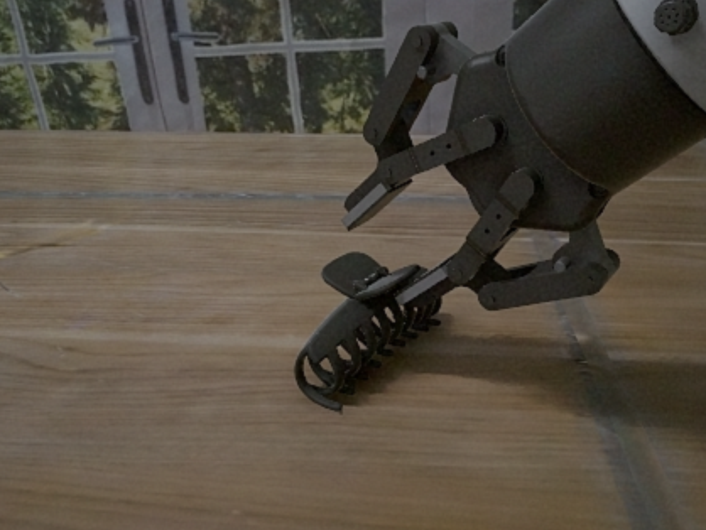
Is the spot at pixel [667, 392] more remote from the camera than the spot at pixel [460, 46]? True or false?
True
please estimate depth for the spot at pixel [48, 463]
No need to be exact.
About 31 cm.
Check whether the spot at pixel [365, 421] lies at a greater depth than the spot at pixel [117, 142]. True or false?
False
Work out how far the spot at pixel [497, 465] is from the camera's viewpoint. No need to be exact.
It's 30 cm away.
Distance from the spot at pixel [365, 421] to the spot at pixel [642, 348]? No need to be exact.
17 cm or so.
